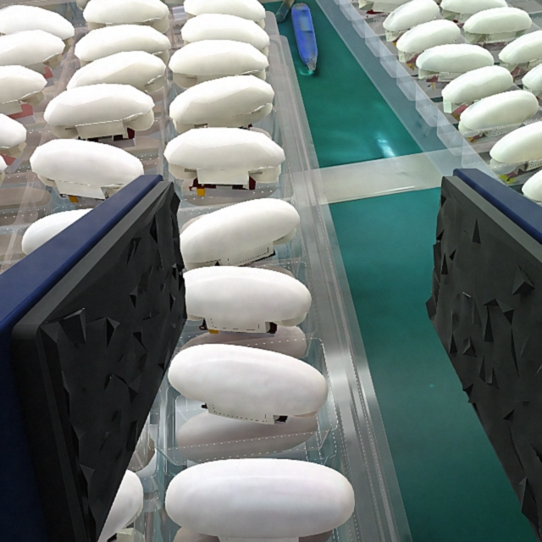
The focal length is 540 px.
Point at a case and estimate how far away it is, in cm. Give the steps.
Location: (252, 501)
Opposite edges: (165, 500), (353, 500)
Size in pixels = 353 - 165 = 188 px
Physical size: about 6.1 cm
Depth = focal length * physical size / size in pixels = 540 * 6.1 / 188 = 17.5 cm
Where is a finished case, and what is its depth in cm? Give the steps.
Location: (495, 106)
Opposite edges: (460, 116), (538, 103)
Size in pixels = sqrt((538 - 460)^2 + (116 - 103)^2) = 79 px
Physical size: about 5.8 cm
Depth = focal length * physical size / size in pixels = 540 * 5.8 / 79 = 39.6 cm
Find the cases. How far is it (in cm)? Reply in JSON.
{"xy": [92, 166], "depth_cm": 26.6}
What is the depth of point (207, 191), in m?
0.291
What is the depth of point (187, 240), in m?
0.249
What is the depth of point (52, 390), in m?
0.044
